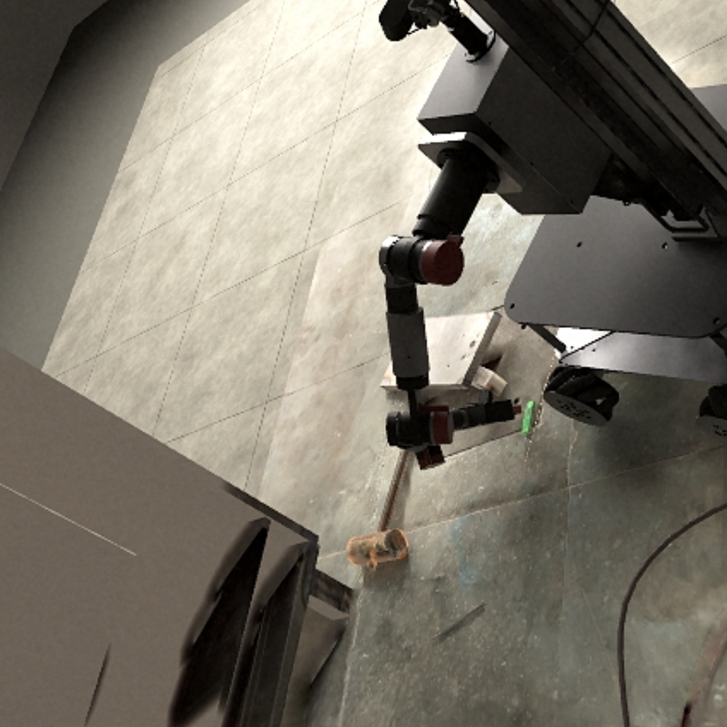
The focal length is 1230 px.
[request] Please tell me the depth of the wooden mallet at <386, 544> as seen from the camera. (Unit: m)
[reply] ~2.80 m
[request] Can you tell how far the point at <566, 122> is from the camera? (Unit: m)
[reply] ~2.14 m
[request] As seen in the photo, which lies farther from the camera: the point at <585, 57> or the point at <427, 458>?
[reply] the point at <427, 458>
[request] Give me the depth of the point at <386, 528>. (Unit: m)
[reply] ~2.89 m
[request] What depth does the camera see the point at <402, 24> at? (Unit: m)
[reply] ~2.05 m
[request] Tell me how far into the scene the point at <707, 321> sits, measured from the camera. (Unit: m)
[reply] ~2.09 m
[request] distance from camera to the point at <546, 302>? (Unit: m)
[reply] ~2.42 m
